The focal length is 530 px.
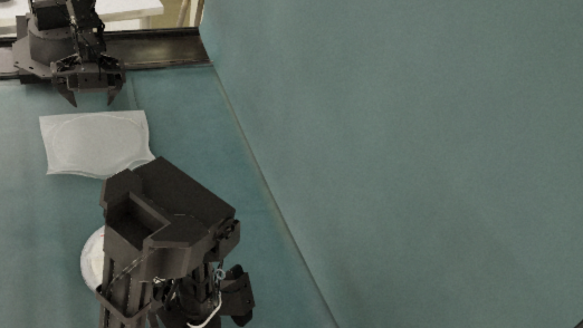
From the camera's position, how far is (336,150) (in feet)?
2.88

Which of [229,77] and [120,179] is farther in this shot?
[229,77]

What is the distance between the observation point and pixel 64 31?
3.905 ft

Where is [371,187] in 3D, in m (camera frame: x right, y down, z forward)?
(0.118, 0.036, 0.797)

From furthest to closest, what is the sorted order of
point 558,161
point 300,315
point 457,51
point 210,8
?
point 210,8 > point 300,315 > point 457,51 > point 558,161

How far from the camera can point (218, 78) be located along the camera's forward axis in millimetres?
1375

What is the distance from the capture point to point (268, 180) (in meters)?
1.13

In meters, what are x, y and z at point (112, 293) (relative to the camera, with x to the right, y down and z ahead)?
(-0.155, 0.112, 0.449)

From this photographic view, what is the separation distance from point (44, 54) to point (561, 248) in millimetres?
1115

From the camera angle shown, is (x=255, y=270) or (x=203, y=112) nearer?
(x=255, y=270)

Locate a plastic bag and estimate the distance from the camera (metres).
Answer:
[104,155], 1.077 metres

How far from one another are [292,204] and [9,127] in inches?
24.74

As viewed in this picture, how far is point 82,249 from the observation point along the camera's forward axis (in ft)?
3.03

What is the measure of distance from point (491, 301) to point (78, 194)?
0.76m

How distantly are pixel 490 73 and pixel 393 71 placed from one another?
16.9cm

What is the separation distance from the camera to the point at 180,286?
57.9 centimetres

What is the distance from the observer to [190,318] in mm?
600

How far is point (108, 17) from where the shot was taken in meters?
1.55
